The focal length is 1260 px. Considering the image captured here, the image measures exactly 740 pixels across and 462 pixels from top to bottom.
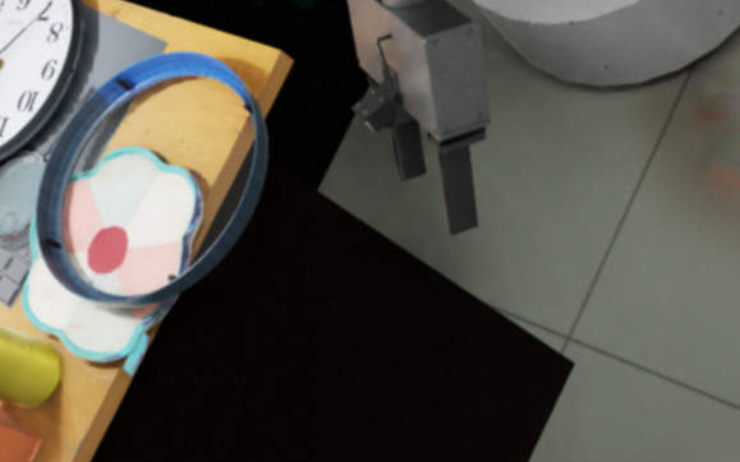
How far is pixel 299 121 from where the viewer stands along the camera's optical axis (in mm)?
2406

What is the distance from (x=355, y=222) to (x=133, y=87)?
1.004 ft

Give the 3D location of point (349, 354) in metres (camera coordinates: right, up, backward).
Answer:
(-0.024, -0.146, -1.496)

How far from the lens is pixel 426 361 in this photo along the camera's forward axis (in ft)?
5.354

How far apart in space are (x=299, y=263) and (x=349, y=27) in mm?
1135

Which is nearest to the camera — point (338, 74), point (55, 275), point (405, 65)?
point (405, 65)

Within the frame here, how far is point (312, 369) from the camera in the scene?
1450 millimetres

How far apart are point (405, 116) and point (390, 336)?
53.1 centimetres

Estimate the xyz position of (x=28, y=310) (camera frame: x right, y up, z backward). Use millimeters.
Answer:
(-334, -78, -1232)

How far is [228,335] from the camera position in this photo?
1318 mm

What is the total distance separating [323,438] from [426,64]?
71.7 centimetres

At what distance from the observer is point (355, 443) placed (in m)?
1.567

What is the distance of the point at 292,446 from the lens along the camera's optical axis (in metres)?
1.466

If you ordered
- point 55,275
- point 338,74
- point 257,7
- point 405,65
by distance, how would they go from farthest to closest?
point 257,7 → point 338,74 → point 55,275 → point 405,65

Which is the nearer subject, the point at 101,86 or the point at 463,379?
the point at 101,86

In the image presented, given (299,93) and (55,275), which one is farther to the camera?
(299,93)

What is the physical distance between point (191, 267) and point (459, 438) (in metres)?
0.760

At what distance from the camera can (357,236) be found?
4.708 feet

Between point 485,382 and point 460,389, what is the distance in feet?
0.191

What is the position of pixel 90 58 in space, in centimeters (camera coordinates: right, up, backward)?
(-29.8, 18.4, -133.9)

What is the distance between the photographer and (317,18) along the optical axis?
2.472 meters

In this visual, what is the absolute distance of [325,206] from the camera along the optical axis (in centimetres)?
137.4
